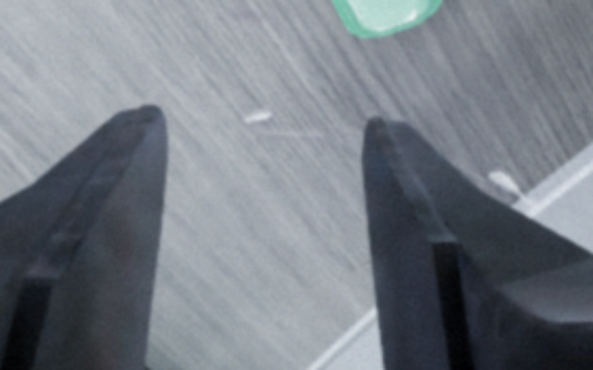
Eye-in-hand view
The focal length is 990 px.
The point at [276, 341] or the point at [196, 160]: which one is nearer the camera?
The point at [196, 160]

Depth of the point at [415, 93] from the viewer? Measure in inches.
11.7in

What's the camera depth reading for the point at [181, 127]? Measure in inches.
11.9in

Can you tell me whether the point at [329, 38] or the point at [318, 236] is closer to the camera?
The point at [329, 38]

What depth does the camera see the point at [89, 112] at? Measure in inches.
11.7in

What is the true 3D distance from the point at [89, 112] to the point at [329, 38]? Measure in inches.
2.9in

